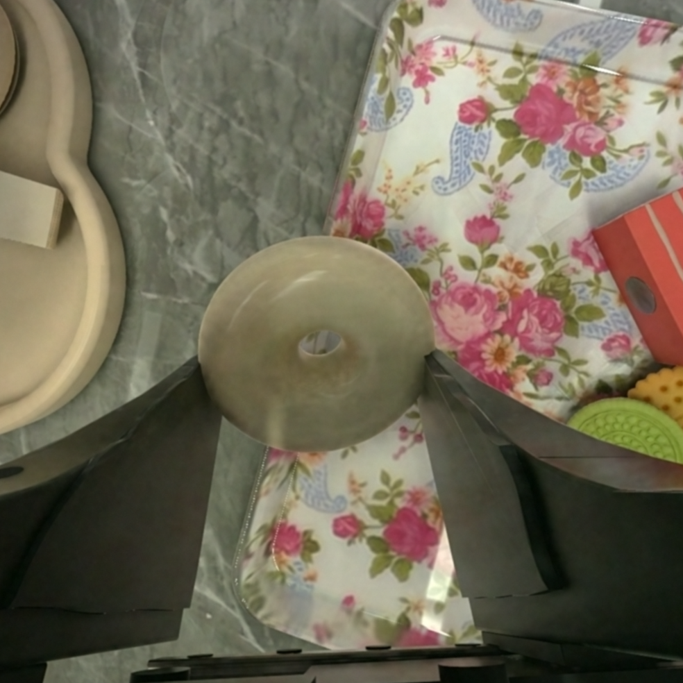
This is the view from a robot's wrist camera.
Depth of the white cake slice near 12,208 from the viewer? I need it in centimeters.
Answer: Roughly 18.5 cm from the viewpoint.
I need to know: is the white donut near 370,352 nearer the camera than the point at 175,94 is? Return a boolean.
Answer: true
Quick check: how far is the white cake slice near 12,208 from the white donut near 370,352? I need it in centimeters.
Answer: Estimated: 17.4 cm.
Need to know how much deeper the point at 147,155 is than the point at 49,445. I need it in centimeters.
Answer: Around 13.6 cm, I think.
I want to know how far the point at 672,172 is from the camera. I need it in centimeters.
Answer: Roughly 18.7 cm from the viewpoint.
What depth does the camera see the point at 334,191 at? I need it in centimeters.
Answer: 18.7 cm from the camera.
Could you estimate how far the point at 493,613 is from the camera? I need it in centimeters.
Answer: It's 9.1 cm away.
